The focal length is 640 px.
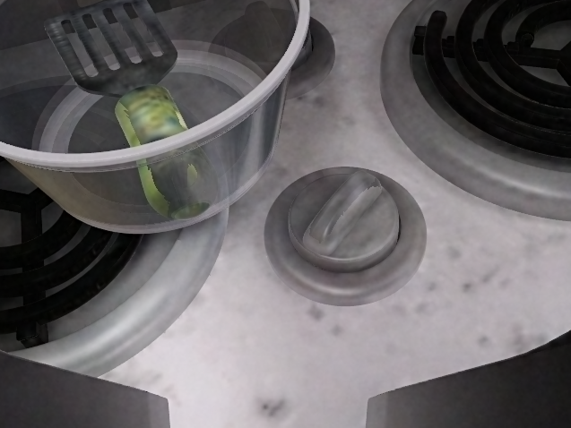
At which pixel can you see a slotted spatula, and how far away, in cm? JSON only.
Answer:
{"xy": [144, 105], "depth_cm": 19.3}

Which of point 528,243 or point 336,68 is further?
point 336,68

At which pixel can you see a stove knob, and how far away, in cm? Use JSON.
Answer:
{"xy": [359, 218], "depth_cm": 20.4}

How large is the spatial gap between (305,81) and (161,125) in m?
0.08

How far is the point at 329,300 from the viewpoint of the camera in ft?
0.65

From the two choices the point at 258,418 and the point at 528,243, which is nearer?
the point at 258,418

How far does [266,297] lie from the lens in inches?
8.03

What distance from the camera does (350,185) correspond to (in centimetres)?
20.1

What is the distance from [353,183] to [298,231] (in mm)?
23

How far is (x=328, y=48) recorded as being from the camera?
0.864 ft

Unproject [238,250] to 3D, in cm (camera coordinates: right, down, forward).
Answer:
(-1.6, 1.2, 21.5)

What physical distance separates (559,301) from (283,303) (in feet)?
0.28

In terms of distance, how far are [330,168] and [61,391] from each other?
6.99 inches

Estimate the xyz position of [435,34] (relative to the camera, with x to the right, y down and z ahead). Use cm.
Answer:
(5.7, -6.8, 24.4)

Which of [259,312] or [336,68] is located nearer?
[259,312]

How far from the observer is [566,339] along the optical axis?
42 millimetres

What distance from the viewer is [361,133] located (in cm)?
24.2

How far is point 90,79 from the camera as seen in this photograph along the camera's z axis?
19.9 centimetres

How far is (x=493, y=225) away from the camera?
0.21m
